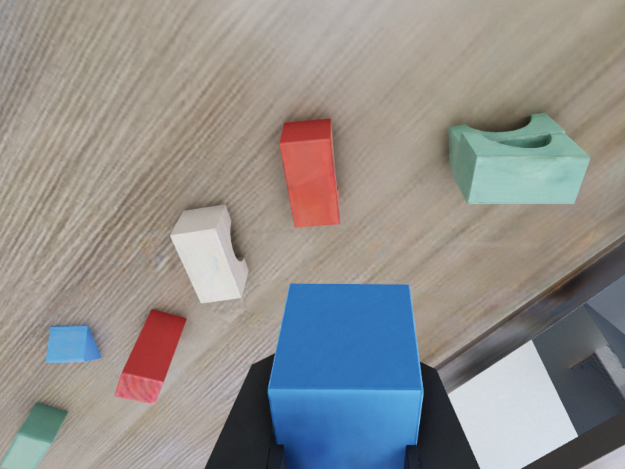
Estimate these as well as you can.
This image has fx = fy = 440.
Project the fingertip-to-red block seen at column 146, row 377 vector onto the approach axis: how long is it?
11.9cm

How far should I advance the hand so its fingertips are level with the green arch block seen at column 513, row 183?
12.6cm

Where is the green arch block seen at column 513, row 183 left-right relative to the gripper fingers, and how far?
right: 8.6cm

Quick check: fingertips to the red arch block seen at column 316, row 188, along the approach axis, how far?
15.3cm

In this wrist-cam shot, is the blue triangular block seen at column 82, row 337 on the left or the right side of the fingers?
left

left or right to line up w/ the natural wood arch block seen at column 213, row 276?
left

